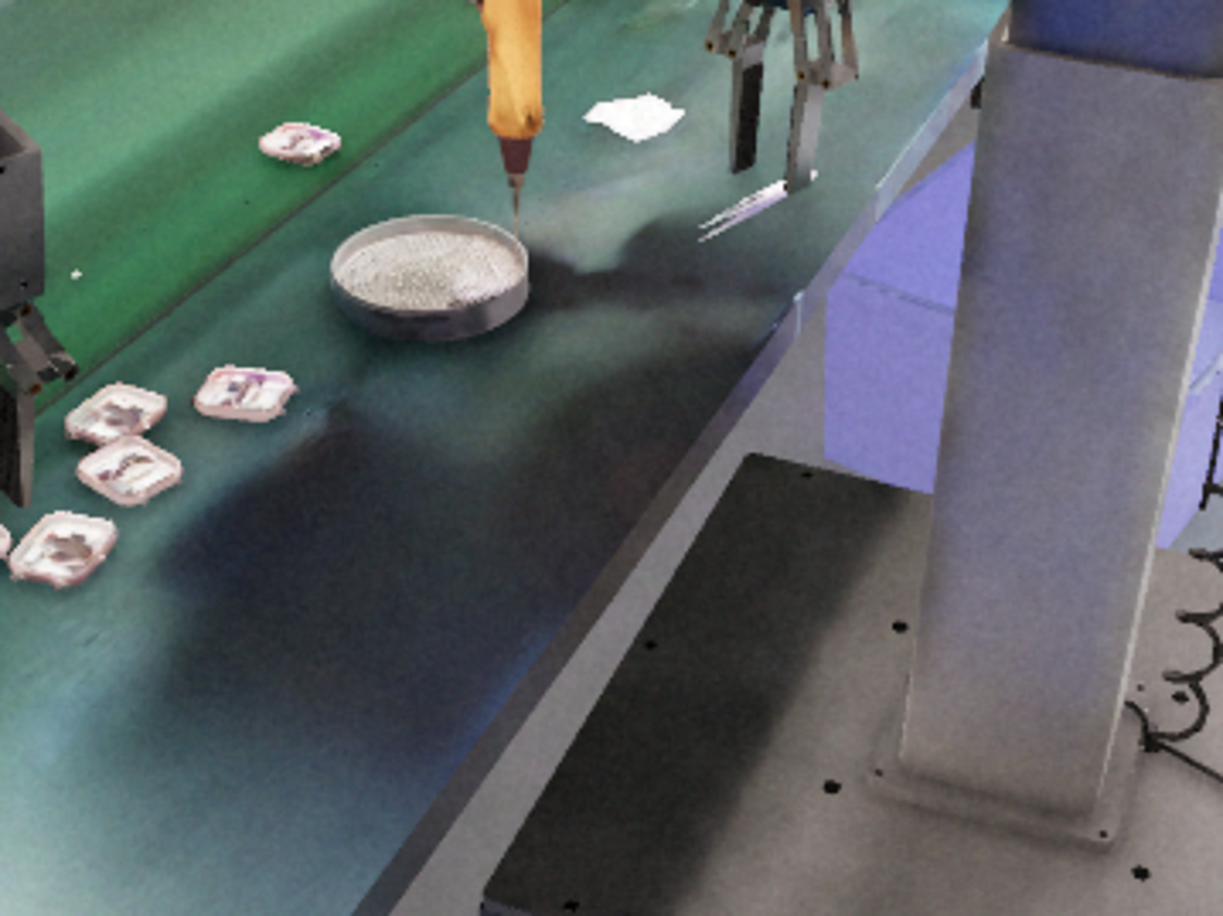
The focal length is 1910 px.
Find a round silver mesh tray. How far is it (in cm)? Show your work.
Pixel: (390, 270)
Edges: (331, 277), (528, 277)
Size in pixels = 528 - 331 = 197 px
Actual size ≈ 12.1 cm
Depth = focal length × actual size / size in pixels = 1910 × 12.1 / 197 = 117.3 cm
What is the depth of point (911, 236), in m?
2.27
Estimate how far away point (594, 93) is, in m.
1.40
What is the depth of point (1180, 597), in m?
1.54
